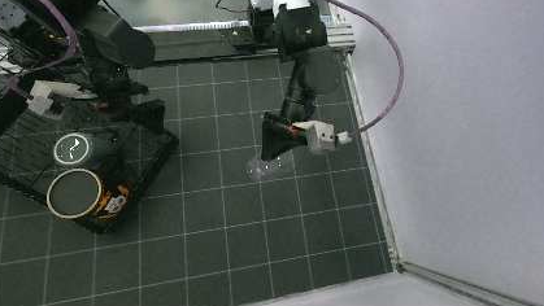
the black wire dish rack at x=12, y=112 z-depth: 67.4 centimeters
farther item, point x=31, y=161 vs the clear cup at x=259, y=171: Point x=31, y=161
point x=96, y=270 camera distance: 60.8 centimeters
